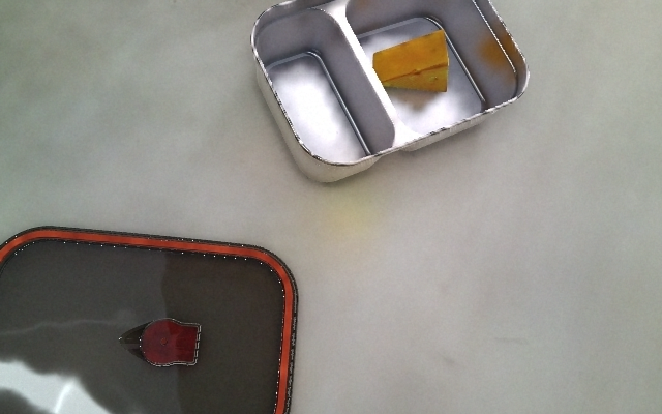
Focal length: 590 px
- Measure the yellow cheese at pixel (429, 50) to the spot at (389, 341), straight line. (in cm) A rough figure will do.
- 25 centimeters
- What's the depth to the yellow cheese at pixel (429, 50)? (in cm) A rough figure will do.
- 51 centimeters
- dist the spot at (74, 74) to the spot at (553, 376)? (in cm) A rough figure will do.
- 46 centimeters
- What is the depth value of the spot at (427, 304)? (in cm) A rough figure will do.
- 48 centimeters
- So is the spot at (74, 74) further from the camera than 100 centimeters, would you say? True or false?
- False
